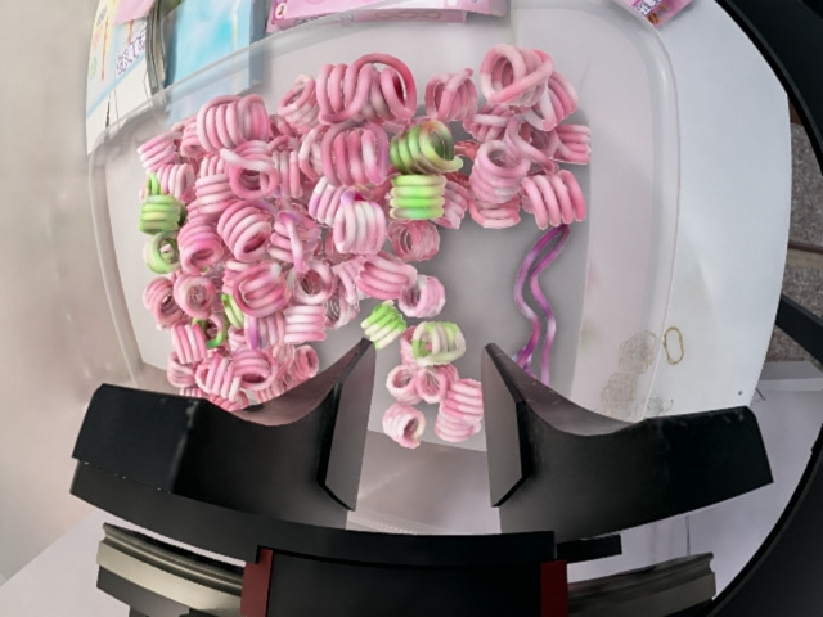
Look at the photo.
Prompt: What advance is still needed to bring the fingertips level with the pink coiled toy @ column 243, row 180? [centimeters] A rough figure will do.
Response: 13 cm.

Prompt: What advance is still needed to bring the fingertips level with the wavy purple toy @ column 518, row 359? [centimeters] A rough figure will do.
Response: 8 cm.

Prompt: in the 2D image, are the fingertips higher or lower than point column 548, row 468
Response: Higher.

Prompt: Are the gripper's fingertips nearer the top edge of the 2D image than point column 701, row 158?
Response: No.

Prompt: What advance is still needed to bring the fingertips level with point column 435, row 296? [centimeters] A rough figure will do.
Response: 11 cm.

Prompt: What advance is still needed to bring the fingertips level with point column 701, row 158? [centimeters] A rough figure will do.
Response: 15 cm.

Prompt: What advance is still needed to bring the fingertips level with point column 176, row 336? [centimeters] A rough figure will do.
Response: 6 cm.

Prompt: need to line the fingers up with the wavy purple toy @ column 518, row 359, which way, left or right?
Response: Right.

